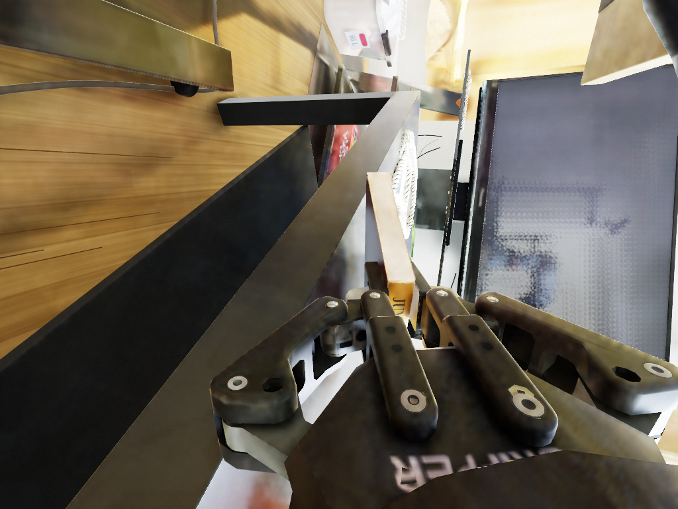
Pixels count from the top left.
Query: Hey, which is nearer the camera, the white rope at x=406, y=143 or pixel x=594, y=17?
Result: That's the white rope at x=406, y=143.
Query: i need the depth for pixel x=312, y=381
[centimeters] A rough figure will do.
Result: About 11 centimeters from the camera.
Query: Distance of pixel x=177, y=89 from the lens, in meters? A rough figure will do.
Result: The camera is 0.58 meters from pixel x=177, y=89.
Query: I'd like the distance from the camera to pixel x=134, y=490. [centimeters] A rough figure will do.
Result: About 12 centimeters from the camera.
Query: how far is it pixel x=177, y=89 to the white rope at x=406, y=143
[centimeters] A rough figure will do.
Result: Just about 46 centimeters.
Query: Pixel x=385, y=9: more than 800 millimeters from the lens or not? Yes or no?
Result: yes
